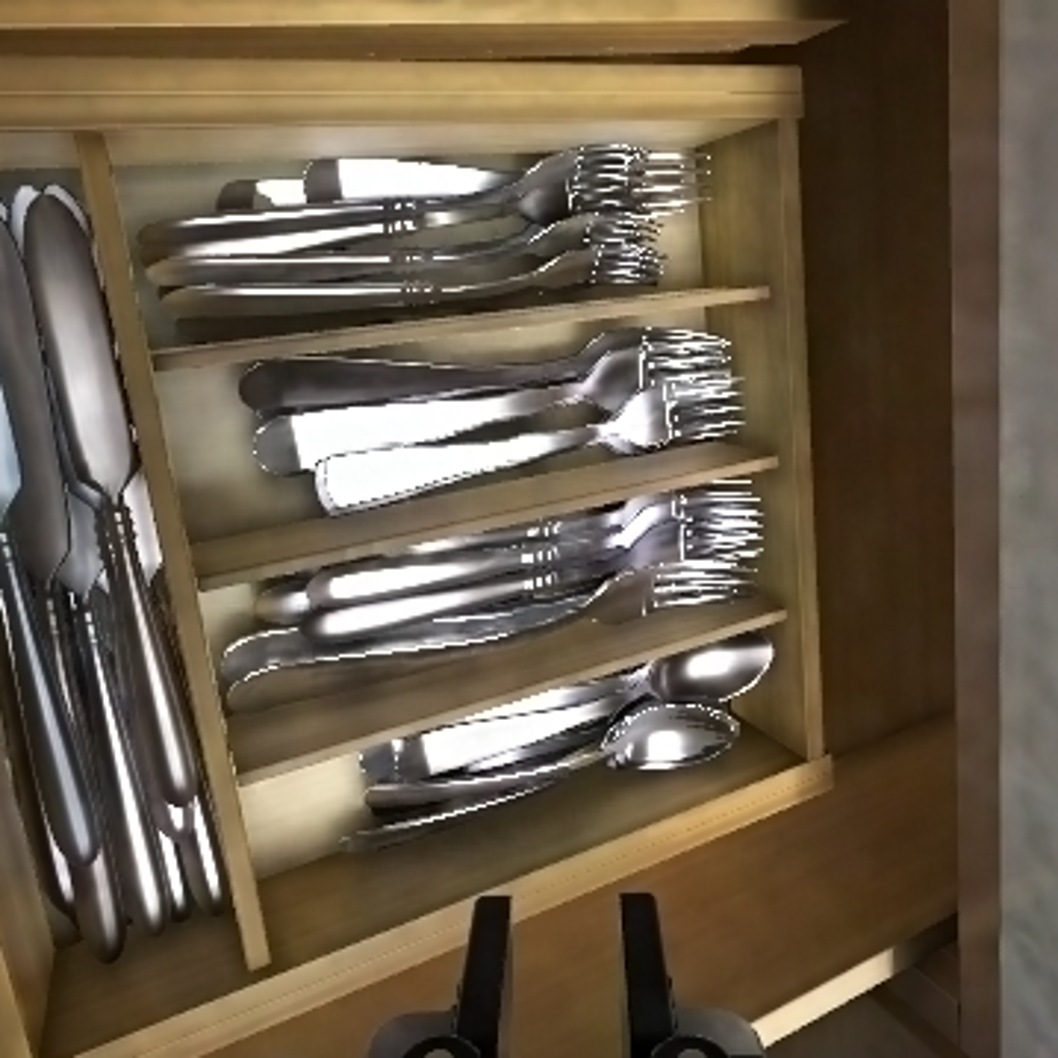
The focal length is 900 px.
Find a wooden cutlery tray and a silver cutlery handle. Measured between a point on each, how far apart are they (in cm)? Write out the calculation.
Wooden cutlery tray: at (148, 157), depth: about 27.9 cm
Silver cutlery handle: at (54, 272), depth: about 26.5 cm
Gap in the image plane: about 4.4 cm
Depth gap = 27.9 - 26.5 = 1.4 cm
Straight-line distance = sqrt(gap in the image plane^2 + depth gap^2) = sqrt(4.4^2 + 1.4^2) = 4.6 cm
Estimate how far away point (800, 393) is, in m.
0.352
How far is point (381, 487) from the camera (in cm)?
32.4
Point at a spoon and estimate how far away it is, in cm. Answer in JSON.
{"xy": [437, 791], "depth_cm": 34.9}
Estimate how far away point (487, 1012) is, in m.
0.133
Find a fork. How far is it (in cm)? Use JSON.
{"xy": [313, 434], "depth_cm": 32.0}
